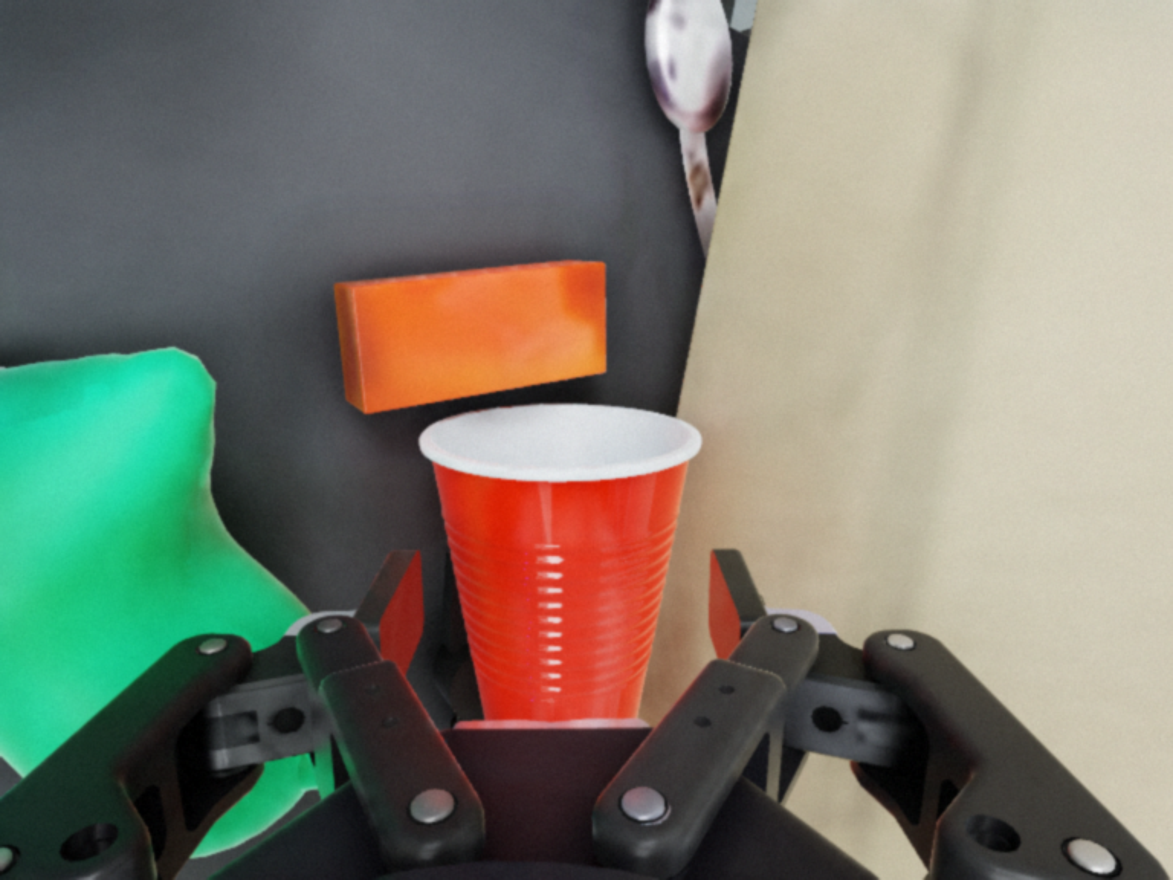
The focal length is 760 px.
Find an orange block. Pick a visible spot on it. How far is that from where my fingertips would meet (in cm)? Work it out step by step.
Where the fingertips would meet: pixel (565, 573), depth ≈ 19.2 cm
Orange block: pixel (443, 341), depth ≈ 20.6 cm
Forward = object depth - fingertip depth = 20.6 - 19.2 = 1.4 cm
Right of the fingertips ≈ -3.3 cm
Down from the fingertips ≈ -6.0 cm
Straight-line distance = sqrt(forward^2 + right^2 + down^2) = sqrt(1.4^2 + (-3.3)^2 + (-6.0)^2) = 7.0 cm
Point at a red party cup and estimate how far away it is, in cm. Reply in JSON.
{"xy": [524, 494], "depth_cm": 17.9}
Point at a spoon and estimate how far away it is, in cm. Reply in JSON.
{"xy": [691, 46], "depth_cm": 23.0}
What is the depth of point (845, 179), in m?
0.203
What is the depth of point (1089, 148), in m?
0.180
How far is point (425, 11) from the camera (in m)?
0.204
